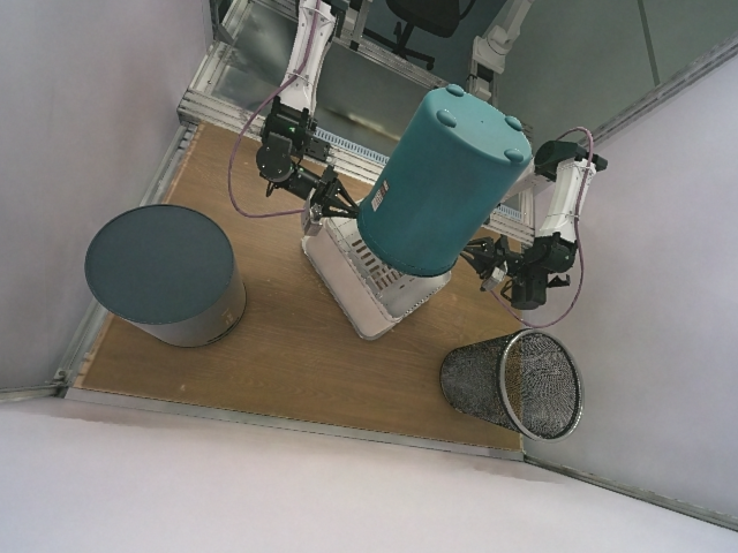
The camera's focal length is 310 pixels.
The estimated depth of the spot at 333,245 from the camera is 0.738 m.
From the lens, the teal bucket at 451,164 is about 0.447 m away.
From the teal bucket at 451,164 to the spot at 477,51 it is 1.206 m.
The distance from the camera to the black wire mesh waste bin at 503,407 comes out to 0.633 m.
The distance from the camera to the dark grey waste bin at 134,279 comes out to 0.457 m.
From the viewpoint of this photo, the spot at 293,248 is 0.848 m away.
From where the picture was taken, the spot at 462,212 is about 0.500 m away.
